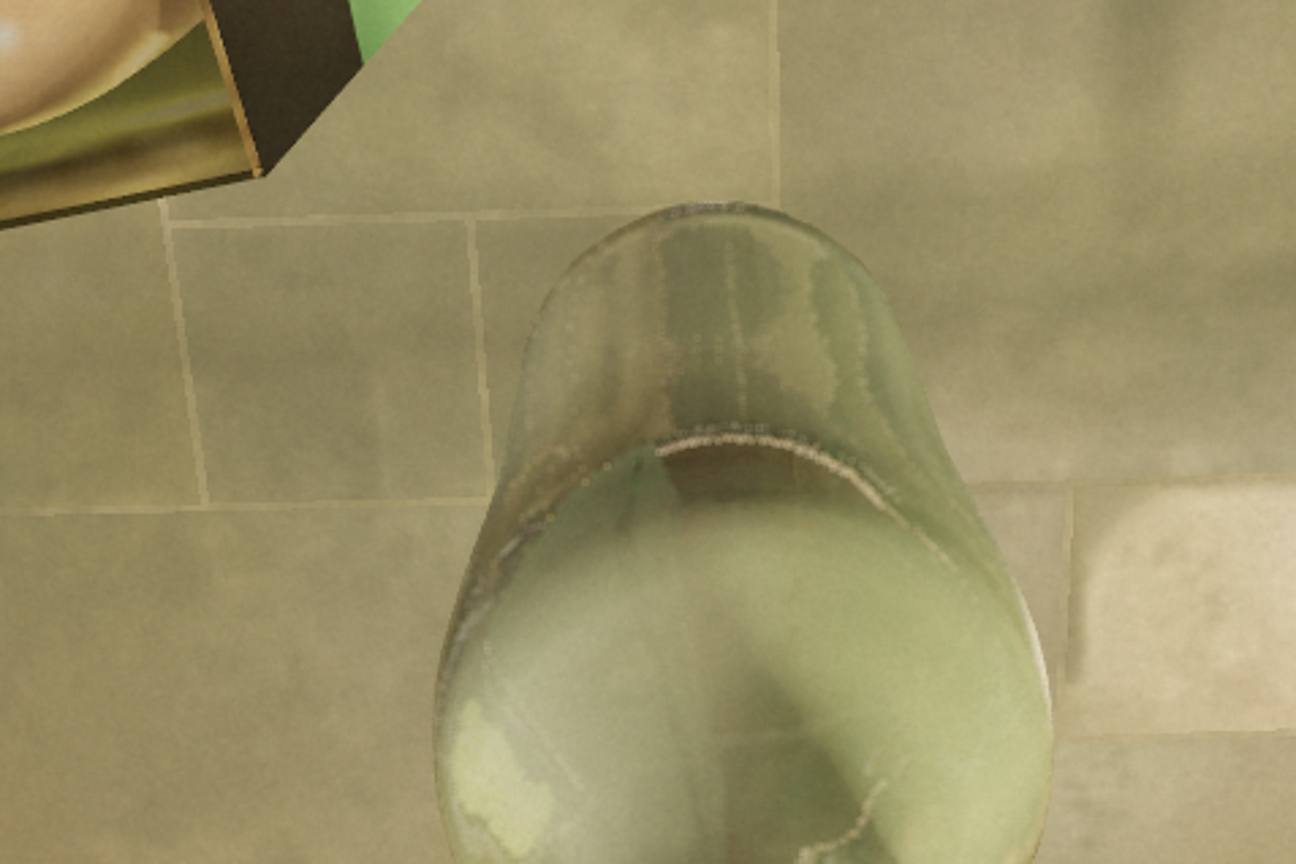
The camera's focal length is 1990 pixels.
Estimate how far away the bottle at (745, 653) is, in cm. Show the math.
Actual span ≈ 4.4 cm
Edge pixels: (442, 649), (1042, 657)
Apparent span = sqrt((1042 - 442)^2 + (657 - 649)^2) = 600 px
Depth = focal length * actual span / apparent span = 1990 * 4.4 / 600 = 14.6 cm
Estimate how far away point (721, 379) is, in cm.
16.4
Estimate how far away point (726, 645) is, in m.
0.133
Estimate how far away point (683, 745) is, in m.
0.129
